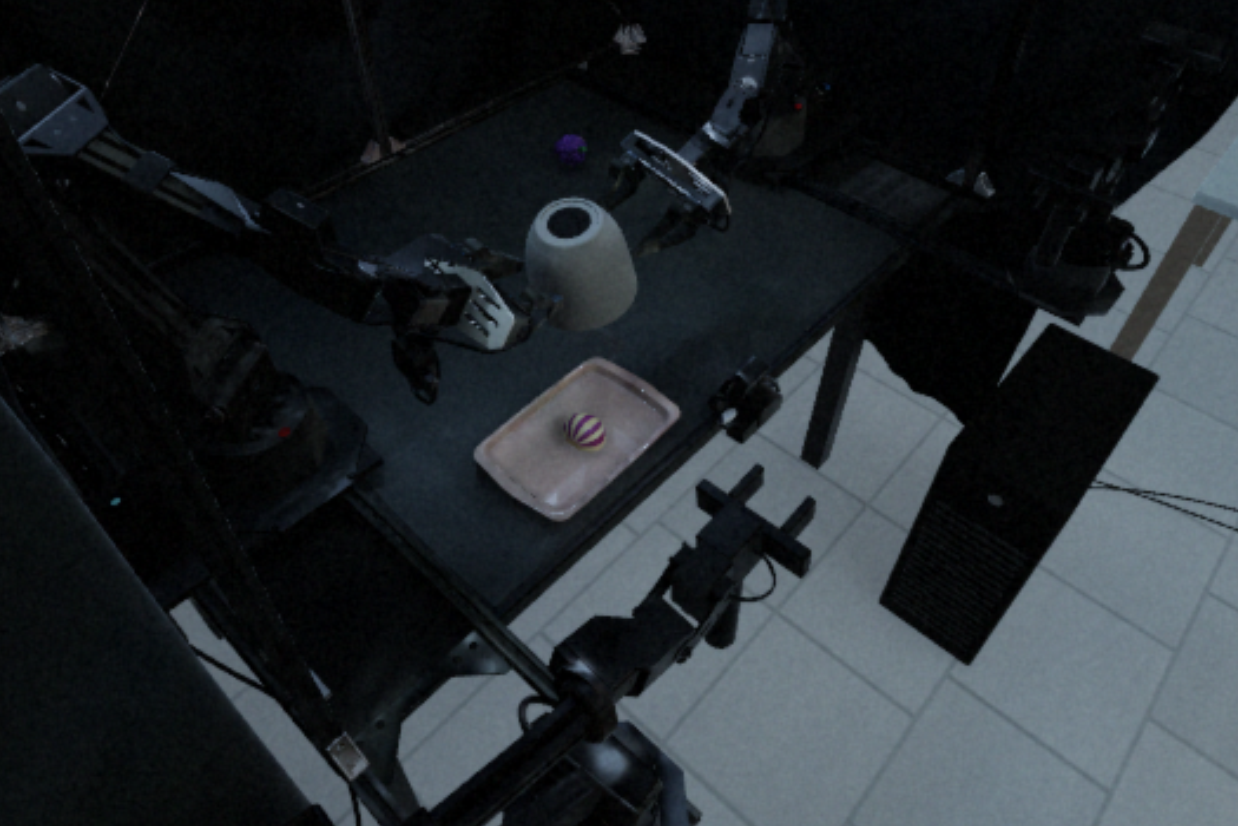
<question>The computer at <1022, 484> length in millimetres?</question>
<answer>625 mm.</answer>
